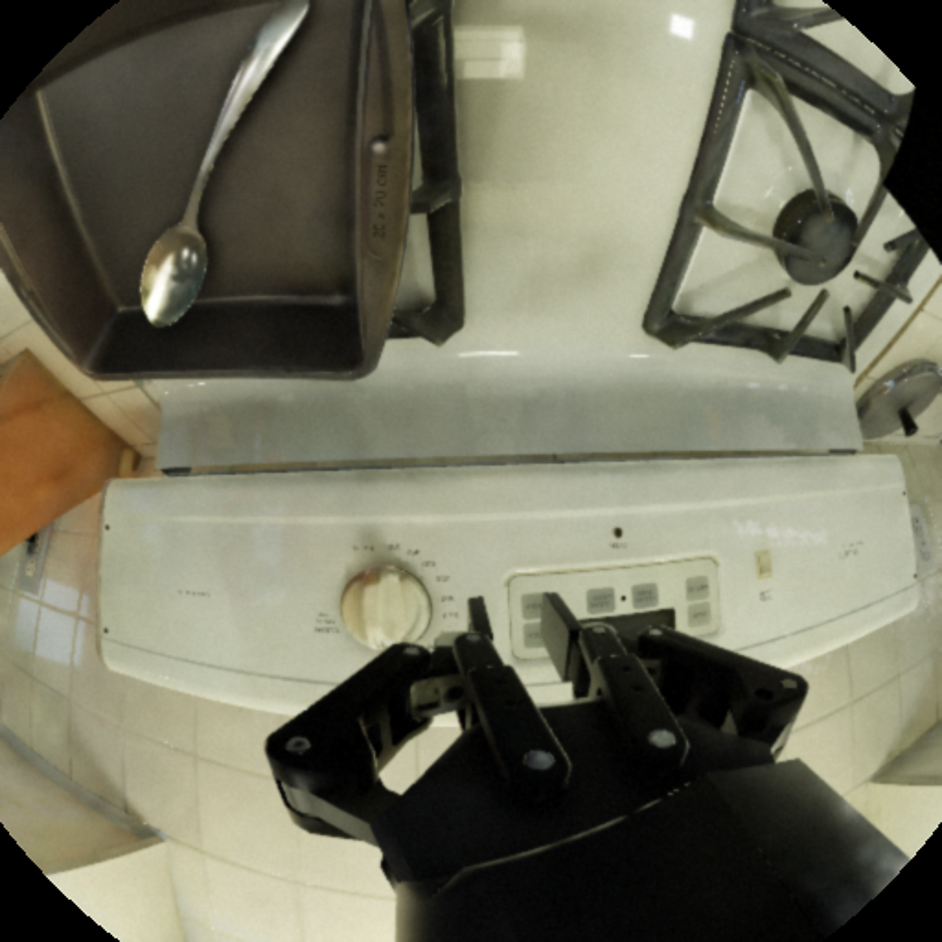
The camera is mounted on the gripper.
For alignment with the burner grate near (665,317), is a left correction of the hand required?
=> No.
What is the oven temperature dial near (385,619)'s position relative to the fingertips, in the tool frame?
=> To get to the oven temperature dial near (385,619): 6.1 cm to the left, 2.4 cm down and 4.8 cm forward.
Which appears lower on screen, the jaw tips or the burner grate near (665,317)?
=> In the camera image, the jaw tips appear lower than the burner grate near (665,317).
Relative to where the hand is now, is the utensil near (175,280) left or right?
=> Looks like left.
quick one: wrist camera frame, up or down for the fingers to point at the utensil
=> Up in the wrist-cam view.
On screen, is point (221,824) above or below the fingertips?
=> Point (221,824) appears below the fingertips in the frame.
